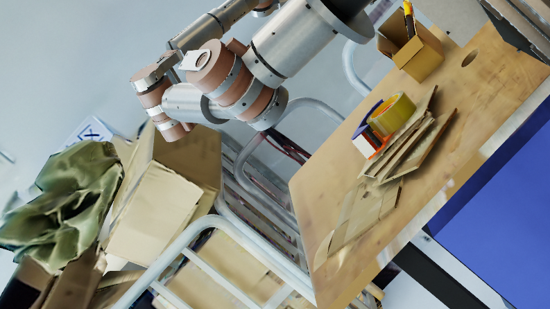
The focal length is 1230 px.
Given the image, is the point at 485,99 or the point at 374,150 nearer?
the point at 485,99

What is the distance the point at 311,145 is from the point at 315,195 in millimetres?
1554

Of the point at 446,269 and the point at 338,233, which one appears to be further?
the point at 446,269

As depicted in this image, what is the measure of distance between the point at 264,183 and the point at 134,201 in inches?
29.41

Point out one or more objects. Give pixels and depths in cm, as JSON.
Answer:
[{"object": "small brown box", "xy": [428, 48], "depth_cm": 268.0}, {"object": "flat carton", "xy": [419, 116], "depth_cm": 247.1}, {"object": "hand trolley", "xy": [362, 89], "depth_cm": 356.8}]

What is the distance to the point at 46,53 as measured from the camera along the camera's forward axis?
13.704 feet

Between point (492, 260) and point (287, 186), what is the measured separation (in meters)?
1.70

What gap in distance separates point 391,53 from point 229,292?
117.6 centimetres

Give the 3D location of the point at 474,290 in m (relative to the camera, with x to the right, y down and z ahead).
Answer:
(0.546, 0.372, 3.364)

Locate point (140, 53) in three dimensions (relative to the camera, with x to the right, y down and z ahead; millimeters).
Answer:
(-460, -347, 4193)

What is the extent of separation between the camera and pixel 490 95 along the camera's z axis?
7.669 feet

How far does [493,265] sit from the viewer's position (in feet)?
8.73

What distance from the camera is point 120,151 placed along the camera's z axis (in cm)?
388.2

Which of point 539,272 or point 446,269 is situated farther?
point 446,269

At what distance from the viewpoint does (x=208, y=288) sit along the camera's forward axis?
3628 mm

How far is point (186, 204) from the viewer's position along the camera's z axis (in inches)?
137.60

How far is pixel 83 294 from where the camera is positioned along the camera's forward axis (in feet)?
12.06

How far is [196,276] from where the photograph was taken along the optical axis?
361.3cm
